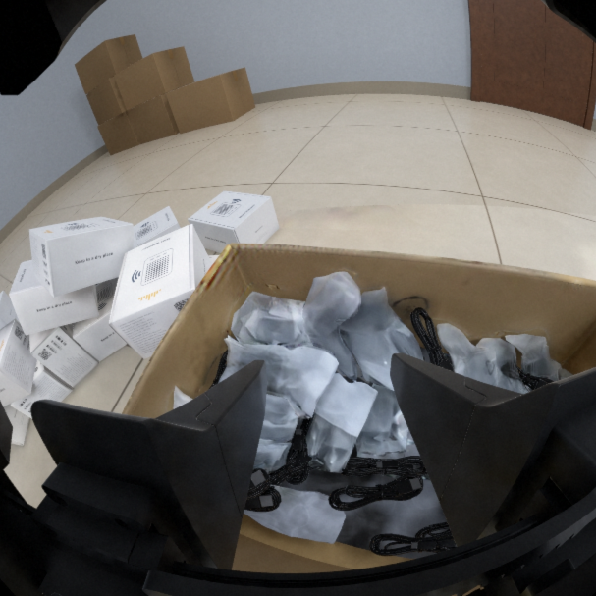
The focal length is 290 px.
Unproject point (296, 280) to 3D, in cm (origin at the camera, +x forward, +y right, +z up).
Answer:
(34.5, -0.2, 2.1)

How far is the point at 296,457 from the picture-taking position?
0.934 ft

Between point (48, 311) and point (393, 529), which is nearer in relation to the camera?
point (393, 529)

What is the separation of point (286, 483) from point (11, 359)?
1.741ft

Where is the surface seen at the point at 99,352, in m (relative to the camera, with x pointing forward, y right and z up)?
(0.488, -0.405, -0.112)

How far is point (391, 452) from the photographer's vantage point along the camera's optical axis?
28.6cm

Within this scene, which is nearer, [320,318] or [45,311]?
[320,318]

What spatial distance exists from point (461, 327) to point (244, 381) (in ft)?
1.046

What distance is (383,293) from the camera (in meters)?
0.310

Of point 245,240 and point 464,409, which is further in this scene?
point 245,240

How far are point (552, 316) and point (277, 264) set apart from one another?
340 mm

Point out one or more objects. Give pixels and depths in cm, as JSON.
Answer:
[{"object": "white box", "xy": [52, 352], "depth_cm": 40.5}, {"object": "crumpled translucent bag", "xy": [528, 345], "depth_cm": 28.1}]

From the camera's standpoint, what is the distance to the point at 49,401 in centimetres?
3.3

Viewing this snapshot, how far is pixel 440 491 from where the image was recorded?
0.210 ft

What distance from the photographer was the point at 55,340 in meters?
0.403

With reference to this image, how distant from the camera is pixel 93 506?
2.9cm

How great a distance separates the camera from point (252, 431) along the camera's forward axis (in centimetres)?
8.0

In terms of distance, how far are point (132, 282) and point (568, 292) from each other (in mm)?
544
